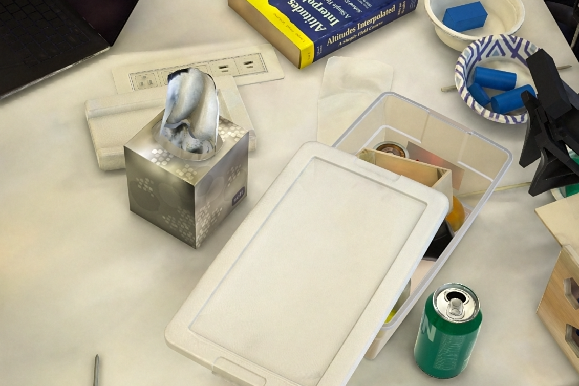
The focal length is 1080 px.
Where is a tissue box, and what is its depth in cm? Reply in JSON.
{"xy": [178, 192], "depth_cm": 131.2}
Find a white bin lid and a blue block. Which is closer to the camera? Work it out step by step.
White bin lid: at (308, 302), depth ≈ 119.7 cm
Blue block: at (463, 19), depth ≈ 166.6 cm
Comparison: 119.7 < 166.6
Closer: white bin lid
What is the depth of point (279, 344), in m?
1.162
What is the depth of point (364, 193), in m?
1.300
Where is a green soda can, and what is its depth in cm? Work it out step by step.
Pixel: (460, 307)
Edges: (420, 323), (477, 337)
Size in the image = sqrt((477 - 420)^2 + (337 - 323)^2) = 59 px
True size ≈ 6.6 cm
Distance = focal length * true size / size in the image = 1080 * 6.6 / 59 = 120.8 cm
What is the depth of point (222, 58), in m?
1.615
